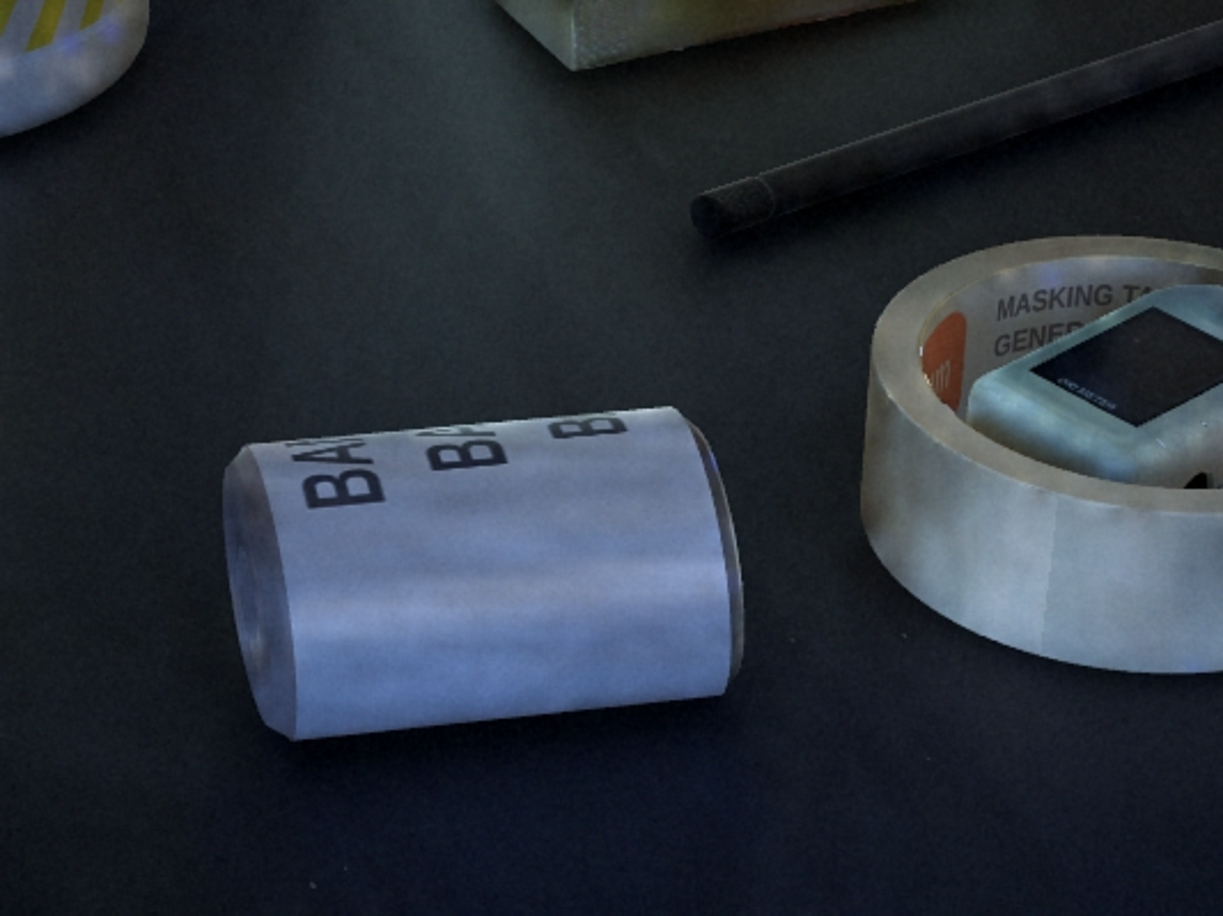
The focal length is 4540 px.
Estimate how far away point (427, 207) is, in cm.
86.4
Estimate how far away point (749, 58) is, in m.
0.92
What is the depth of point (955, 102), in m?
0.91
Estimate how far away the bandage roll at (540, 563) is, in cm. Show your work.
Physical span ≈ 8.1 cm
Endpoints: (232, 596), (736, 543)
Span in the image = √((736 - 232)² + (596 - 543)²) = 507 px
Distance = focal length × physical span / span in the image = 4540 × 8.1 / 507 = 72.5 cm
